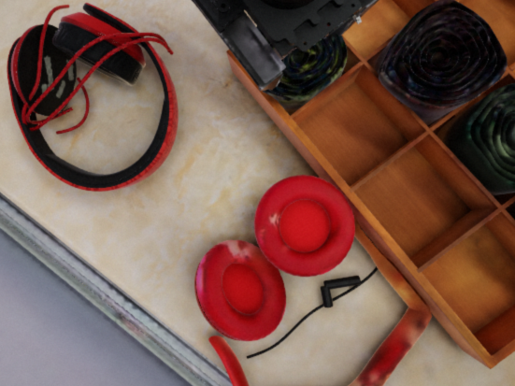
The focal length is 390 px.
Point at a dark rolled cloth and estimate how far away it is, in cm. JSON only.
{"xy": [436, 72], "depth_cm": 32.4}
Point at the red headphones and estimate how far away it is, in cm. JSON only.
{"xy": [296, 240], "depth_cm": 35.2}
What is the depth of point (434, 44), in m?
0.331
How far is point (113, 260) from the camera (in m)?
0.419
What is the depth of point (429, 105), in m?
0.319
